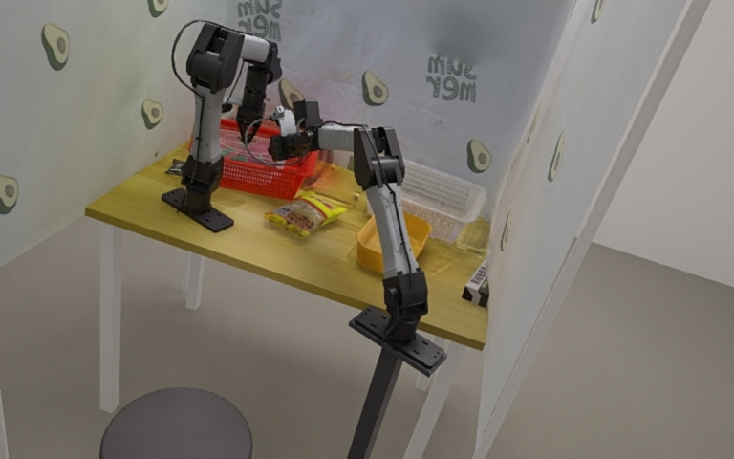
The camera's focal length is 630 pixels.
How far is the yellow pasta bag near <292, 216> from where the picture was taken? Give it in meters. Use a full sentence. Answer: In this image, the depth of the yellow pasta bag near <292, 216> is roughly 1.60 metres.
Depth to the red plastic basket near <281, 187>, please. Give it in meters. Use a full sentence. Answer: Along the camera's viewing axis, the red plastic basket near <281, 187> is 1.72 metres out.
What depth does the camera see the noodle box near <477, 287> at? Give it in meters. Use a full sentence. Answer: The camera sees the noodle box near <477, 287> at a depth of 1.53 metres.
What distance separates pixel <280, 72> from the camera? Give it in meters. Use a full sentence. Answer: Relative to the camera, pixel <280, 72> sits at a depth of 1.73 metres.
I'd like to know how much farther the white plastic basket near <444, 231> is than pixel <211, 36> from where the camera is. Give it in meters. Use a full sentence. Answer: The distance from the camera to the white plastic basket near <444, 231> exceeds that to pixel <211, 36> by 0.32 metres.
Which is further off, pixel <248, 110> or pixel <388, 368>? Use a full sentence. Answer: Of the pair pixel <248, 110> and pixel <388, 368>, the one farther out is pixel <248, 110>.
